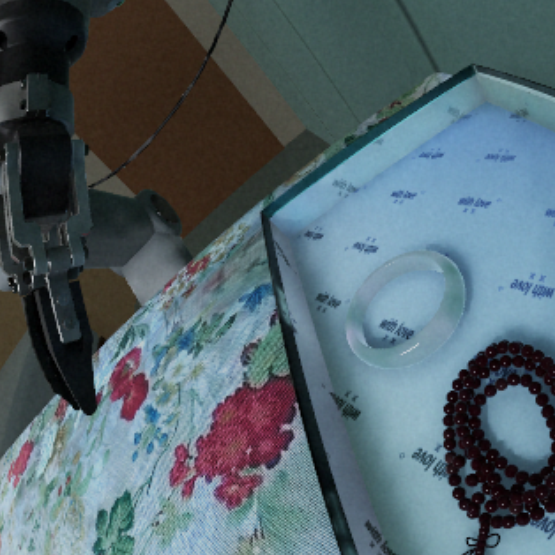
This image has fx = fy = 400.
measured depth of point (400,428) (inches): 7
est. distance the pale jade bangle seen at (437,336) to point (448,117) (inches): 8
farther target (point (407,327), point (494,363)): point (407,327)
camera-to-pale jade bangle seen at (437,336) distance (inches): 7
